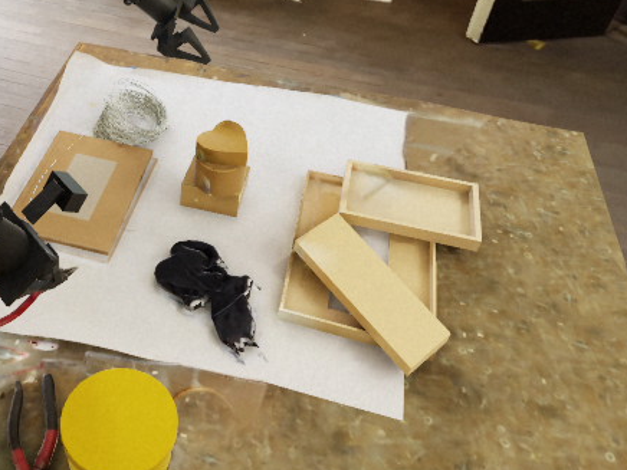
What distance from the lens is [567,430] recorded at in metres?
0.96

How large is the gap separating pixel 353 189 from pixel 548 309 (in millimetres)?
311

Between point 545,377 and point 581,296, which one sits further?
point 581,296

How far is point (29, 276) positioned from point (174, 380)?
270mm

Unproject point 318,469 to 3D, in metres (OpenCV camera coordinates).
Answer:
(-0.004, 0.259, 0.854)

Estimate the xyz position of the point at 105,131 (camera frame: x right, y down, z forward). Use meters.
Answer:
(-0.362, -0.179, 1.169)

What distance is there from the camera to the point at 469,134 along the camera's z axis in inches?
52.64

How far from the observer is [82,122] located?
1173mm

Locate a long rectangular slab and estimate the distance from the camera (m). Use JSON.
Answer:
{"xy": [370, 288], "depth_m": 0.995}

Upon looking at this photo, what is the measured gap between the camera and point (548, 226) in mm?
1205

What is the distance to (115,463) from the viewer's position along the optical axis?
67.0cm

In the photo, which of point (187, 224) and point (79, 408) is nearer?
point (79, 408)

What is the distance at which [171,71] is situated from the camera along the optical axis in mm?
1324

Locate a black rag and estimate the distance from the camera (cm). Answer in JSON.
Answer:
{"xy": [233, 326], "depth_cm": 93.4}

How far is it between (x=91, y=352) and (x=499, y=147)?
0.81 meters

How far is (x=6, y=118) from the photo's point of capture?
2251 millimetres

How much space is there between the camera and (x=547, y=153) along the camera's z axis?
4.383 ft

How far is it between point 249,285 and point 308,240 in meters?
0.11
